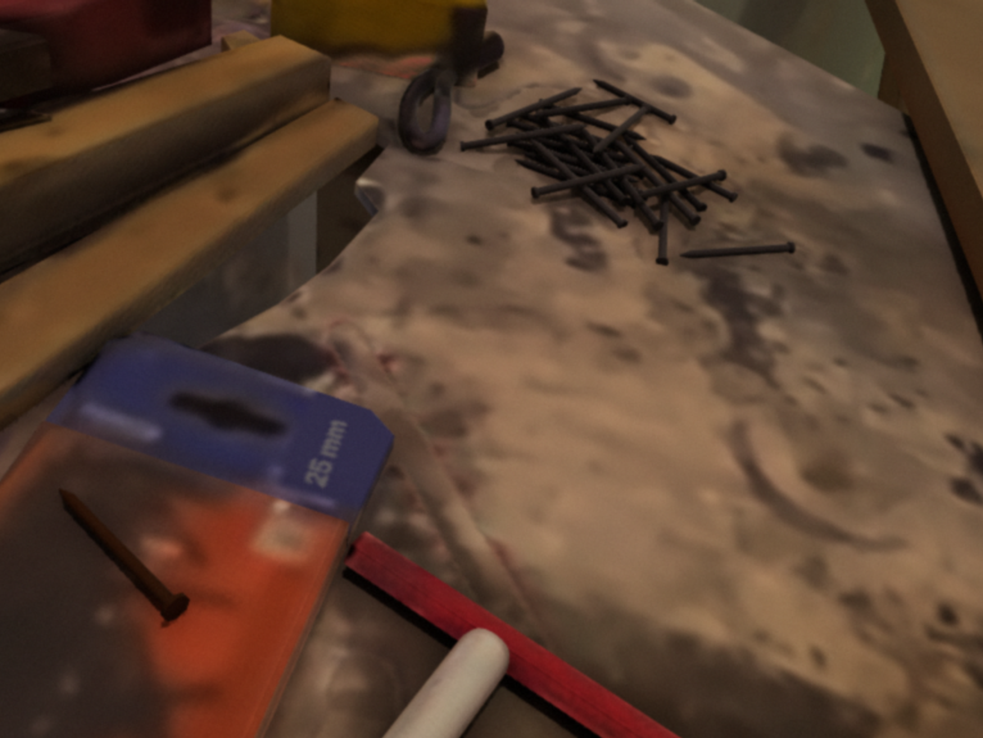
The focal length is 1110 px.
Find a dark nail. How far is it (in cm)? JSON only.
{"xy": [571, 127], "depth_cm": 32.2}
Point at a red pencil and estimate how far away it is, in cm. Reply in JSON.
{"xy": [596, 706], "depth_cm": 19.3}
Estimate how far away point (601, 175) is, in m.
0.312
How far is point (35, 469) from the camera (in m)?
0.212
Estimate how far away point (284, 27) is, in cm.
34.7
